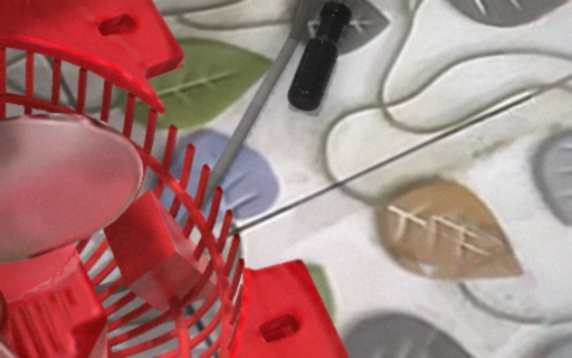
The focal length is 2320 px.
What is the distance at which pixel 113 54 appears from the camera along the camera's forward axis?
86.2 cm

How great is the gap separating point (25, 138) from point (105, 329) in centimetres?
7.7

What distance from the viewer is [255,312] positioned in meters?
0.804

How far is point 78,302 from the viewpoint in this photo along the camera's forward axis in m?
0.848

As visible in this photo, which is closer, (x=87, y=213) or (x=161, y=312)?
(x=87, y=213)

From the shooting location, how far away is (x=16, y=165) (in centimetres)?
85.1

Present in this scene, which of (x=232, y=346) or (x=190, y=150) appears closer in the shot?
(x=232, y=346)

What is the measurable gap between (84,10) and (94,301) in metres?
0.111

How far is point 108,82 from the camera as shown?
86.8cm

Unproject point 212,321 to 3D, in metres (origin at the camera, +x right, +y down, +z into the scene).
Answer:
(-0.027, 0.053, 0.859)

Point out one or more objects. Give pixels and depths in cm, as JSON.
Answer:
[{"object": "gray cable", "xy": [229, 151], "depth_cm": 93.3}, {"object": "black screwdriver", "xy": [321, 48], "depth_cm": 94.9}]

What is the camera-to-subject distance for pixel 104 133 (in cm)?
85.8

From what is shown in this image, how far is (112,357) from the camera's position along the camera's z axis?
88.3 cm

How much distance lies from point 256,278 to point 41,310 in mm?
86

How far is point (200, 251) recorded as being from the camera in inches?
34.25

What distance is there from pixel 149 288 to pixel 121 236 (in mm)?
22

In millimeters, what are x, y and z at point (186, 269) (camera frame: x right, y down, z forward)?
(-37, 33, 861)
